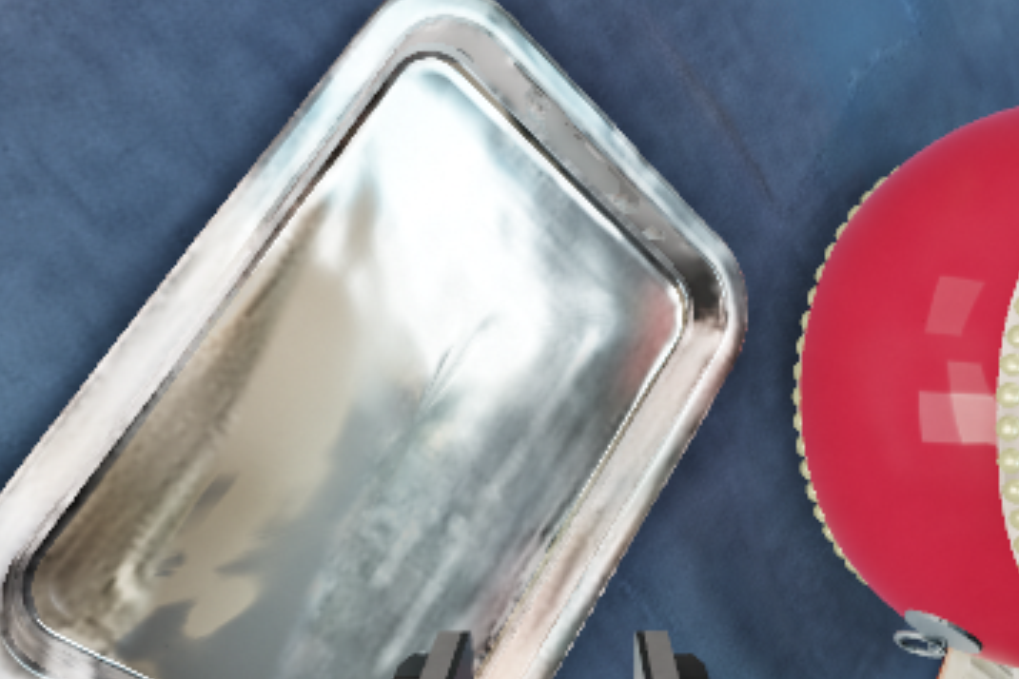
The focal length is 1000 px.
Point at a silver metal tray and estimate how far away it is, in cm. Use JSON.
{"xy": [326, 429], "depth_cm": 31.8}
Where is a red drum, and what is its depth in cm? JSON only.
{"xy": [940, 372], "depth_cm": 34.3}
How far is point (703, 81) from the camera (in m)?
0.391
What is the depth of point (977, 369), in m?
0.337
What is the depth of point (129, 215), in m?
0.284
